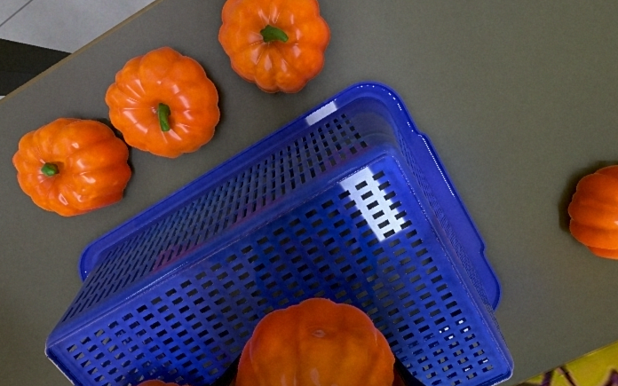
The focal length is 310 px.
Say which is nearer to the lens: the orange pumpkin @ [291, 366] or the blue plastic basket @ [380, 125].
The orange pumpkin.

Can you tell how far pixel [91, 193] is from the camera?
About 249 mm.

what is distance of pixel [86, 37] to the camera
About 933 mm.

